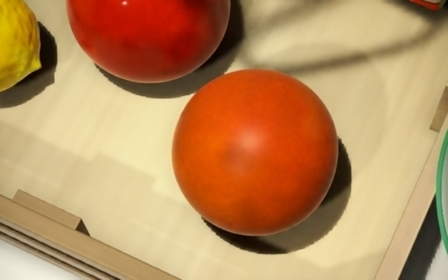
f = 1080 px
The true width of the toy orange at (273,179) is 70 mm.
Looking through the camera, the toy orange at (273,179) is about 435 mm away.
